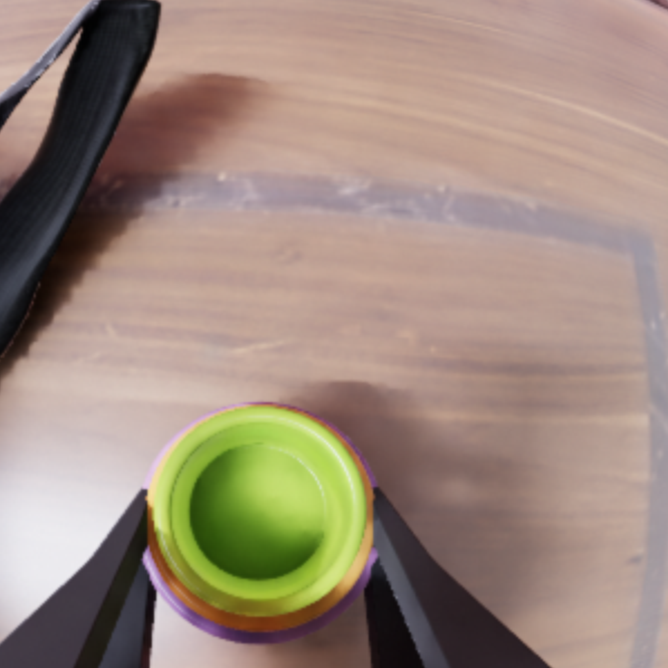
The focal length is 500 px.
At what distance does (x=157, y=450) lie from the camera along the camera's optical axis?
0.562 feet

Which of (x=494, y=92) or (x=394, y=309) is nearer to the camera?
(x=394, y=309)

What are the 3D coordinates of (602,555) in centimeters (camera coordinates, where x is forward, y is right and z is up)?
(18.8, 12.4, -9.5)

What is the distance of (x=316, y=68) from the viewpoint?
22.6 cm

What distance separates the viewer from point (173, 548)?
0.330 ft

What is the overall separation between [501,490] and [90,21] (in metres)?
0.236

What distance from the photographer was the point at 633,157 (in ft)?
0.814

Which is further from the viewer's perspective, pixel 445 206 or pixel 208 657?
pixel 445 206

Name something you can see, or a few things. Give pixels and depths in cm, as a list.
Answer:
- green round container (278,544): 13.5 cm

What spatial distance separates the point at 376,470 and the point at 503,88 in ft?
0.690

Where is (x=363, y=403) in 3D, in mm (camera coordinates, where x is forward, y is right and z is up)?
(188, 11, -26)

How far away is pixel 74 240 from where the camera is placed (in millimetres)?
186

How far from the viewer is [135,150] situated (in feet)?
0.657

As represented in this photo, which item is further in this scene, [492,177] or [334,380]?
[492,177]

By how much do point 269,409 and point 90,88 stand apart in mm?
132

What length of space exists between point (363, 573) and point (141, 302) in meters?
0.130

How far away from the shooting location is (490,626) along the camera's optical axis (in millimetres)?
75

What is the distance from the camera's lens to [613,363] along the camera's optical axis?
0.211 meters
